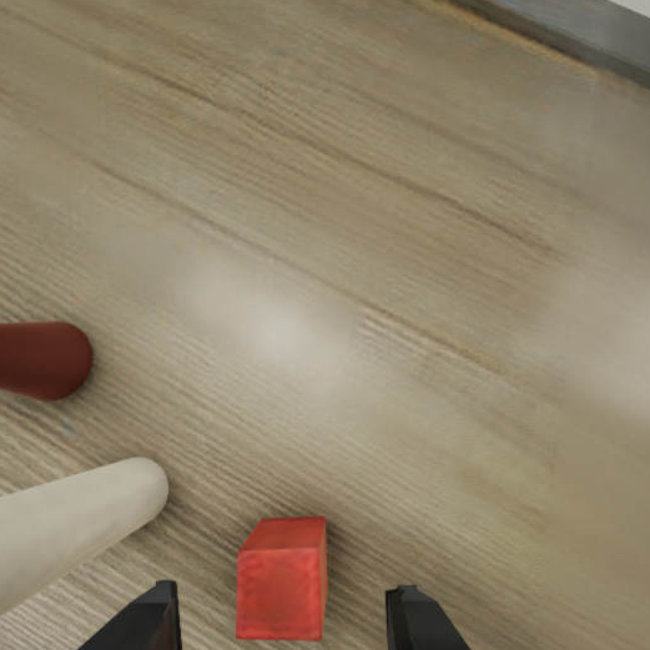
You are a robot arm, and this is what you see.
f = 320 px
Camera-to-pale cylinder at 49,533 range? Answer: Approx. 87 mm.
Camera-to-pixel 512,281 range? Answer: Approx. 149 mm.
Camera-to-red cube at 282,554 range? Answer: Approx. 105 mm.
Camera-to-pixel 338,509 range? Answer: Approx. 133 mm.
Camera-to-pixel 15,426 range? Answer: Approx. 154 mm.
Camera-to-pixel 594,1 range? Answer: Approx. 179 mm.
Which is at less depth: pixel 282,590 or pixel 545,396? Answer: Pixel 282,590.
